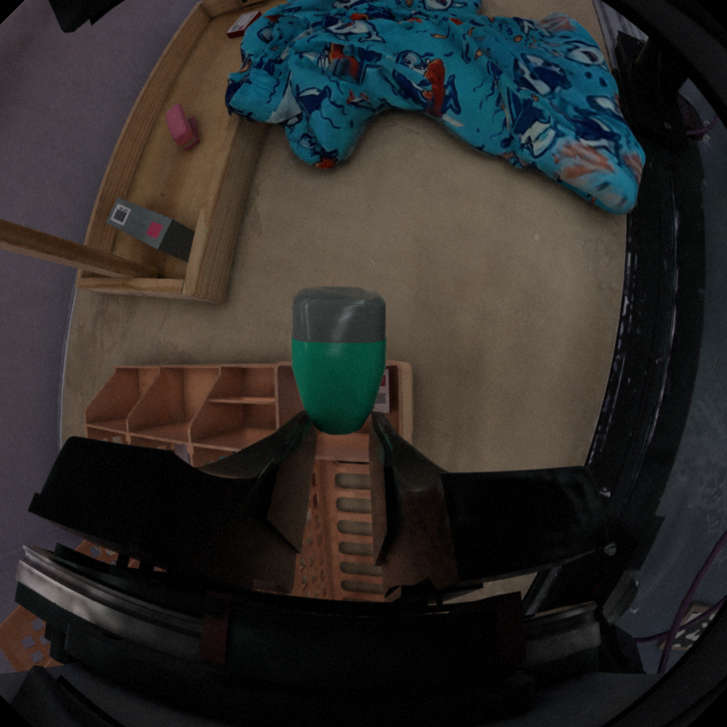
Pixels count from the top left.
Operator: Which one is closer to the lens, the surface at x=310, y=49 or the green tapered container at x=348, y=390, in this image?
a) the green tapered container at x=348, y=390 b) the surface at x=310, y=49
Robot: a
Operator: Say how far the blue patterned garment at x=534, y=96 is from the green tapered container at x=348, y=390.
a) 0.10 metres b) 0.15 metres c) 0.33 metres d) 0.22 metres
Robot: c
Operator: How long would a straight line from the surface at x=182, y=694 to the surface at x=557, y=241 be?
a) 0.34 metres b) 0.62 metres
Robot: a
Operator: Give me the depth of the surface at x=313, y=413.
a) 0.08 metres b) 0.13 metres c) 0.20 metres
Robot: b
